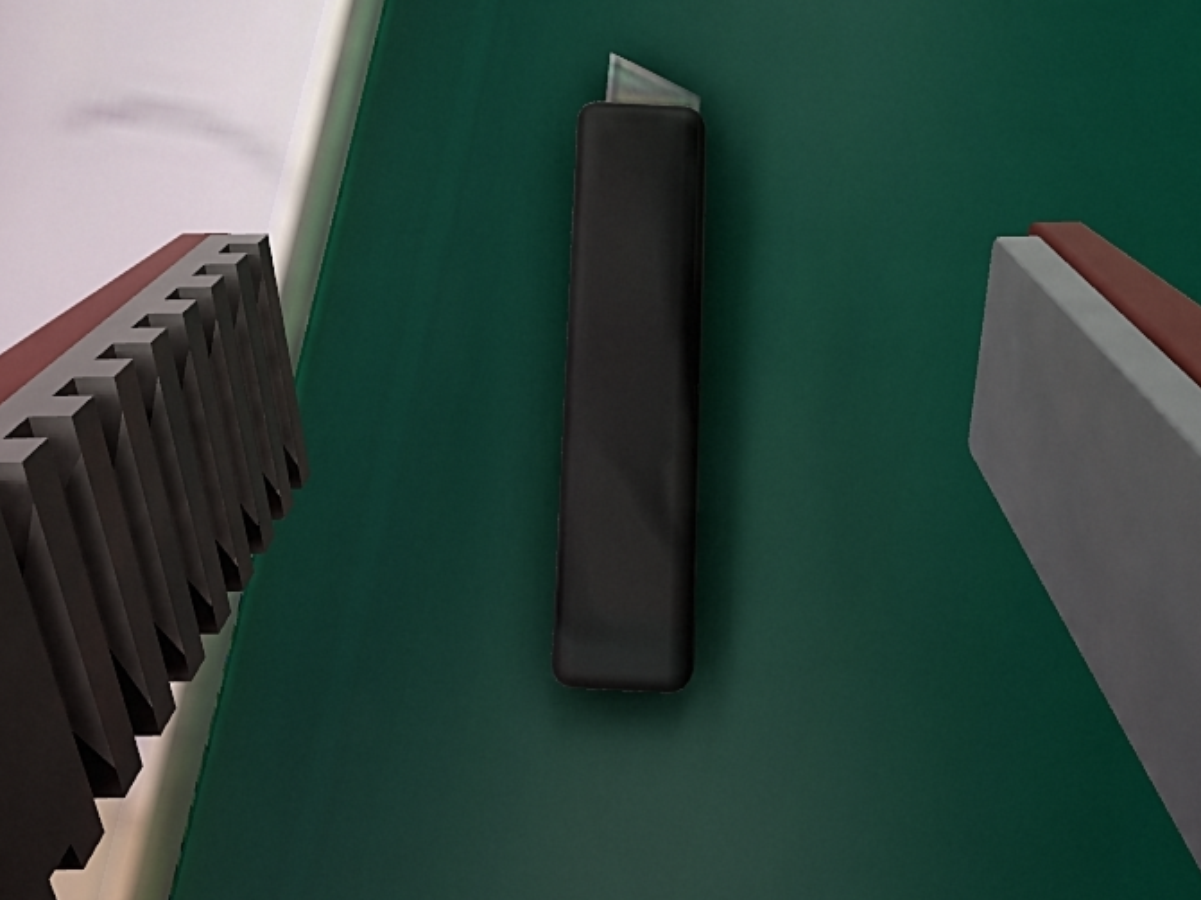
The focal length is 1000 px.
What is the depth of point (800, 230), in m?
0.19
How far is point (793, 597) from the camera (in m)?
0.17
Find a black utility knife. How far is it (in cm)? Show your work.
Location: (621, 337)
Opposite edges: (622, 690), (637, 64)
Size in the image = sqrt((637 - 622)^2 + (690 - 64)^2) = 626 px
True size: about 11.0 cm
Depth = focal length * true size / size in the image = 1000 * 11.0 / 626 = 17.6 cm
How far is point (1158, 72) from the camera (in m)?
0.19
